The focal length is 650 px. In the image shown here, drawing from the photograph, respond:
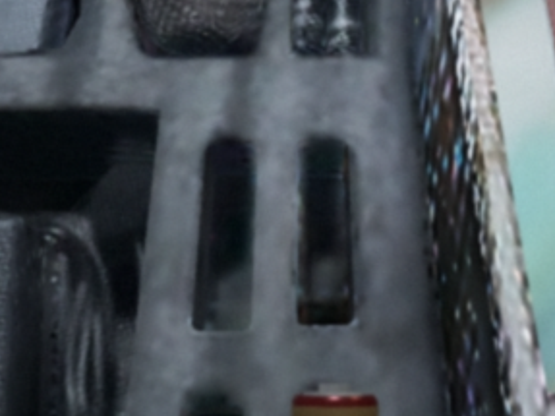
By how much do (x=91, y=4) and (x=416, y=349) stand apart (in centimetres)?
14.9

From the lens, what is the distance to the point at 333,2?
21.6cm

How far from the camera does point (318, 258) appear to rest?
0.20 meters

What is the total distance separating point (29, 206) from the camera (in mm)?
237

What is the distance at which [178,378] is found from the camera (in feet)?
0.54

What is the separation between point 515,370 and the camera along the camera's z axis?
0.11m

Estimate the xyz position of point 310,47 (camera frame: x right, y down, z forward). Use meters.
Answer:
(0.011, -0.053, 0.208)

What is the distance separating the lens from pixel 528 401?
0.11m

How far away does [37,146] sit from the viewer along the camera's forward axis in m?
0.22

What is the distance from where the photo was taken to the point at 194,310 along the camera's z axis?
173mm

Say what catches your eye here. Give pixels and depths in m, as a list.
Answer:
- black antenna (347, 26): 0.210 m

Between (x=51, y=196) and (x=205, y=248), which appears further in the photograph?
(x=51, y=196)

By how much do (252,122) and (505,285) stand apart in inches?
3.83

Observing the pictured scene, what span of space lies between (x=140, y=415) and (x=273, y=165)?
7.3 centimetres

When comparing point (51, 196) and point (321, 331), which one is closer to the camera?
point (321, 331)

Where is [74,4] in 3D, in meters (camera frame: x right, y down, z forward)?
(-0.084, -0.085, 0.268)

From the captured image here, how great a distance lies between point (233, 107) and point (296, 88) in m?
0.02
